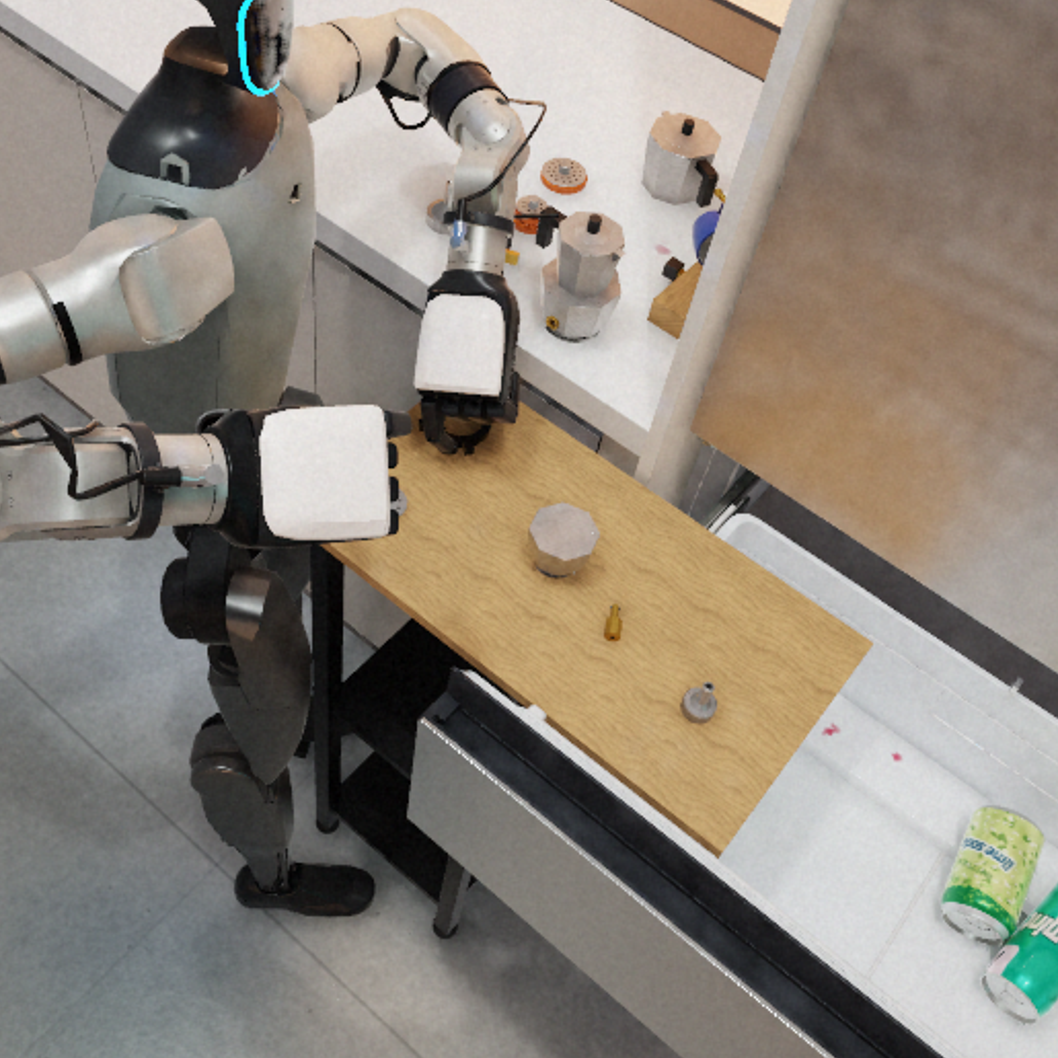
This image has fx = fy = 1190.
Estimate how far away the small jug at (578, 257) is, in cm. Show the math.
Physical size ≈ 7.8 cm
Endpoints: (574, 295), (585, 211)
Size in the image = √((585 - 574)² + (295 - 211)²) = 85 px
Distance = focal length · physical size / size in the image = 1190 · 7.8 / 85 = 109.2 cm
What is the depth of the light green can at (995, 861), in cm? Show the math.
Physical size ≈ 12.6 cm
Endpoints: (970, 938), (1013, 809)
Size in the image = √((1013 - 970)² + (938 - 809)²) = 136 px
Distance = focal length · physical size / size in the image = 1190 · 12.6 / 136 = 110.2 cm
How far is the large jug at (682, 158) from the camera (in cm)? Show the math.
Physical size ≈ 9.6 cm
Endpoints: (676, 204), (688, 115)
Size in the image = √((688 - 676)² + (204 - 115)²) = 90 px
Distance = focal length · physical size / size in the image = 1190 · 9.6 / 90 = 126.9 cm
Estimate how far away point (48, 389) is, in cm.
216.6
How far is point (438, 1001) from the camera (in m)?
1.597
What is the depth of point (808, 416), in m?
1.024
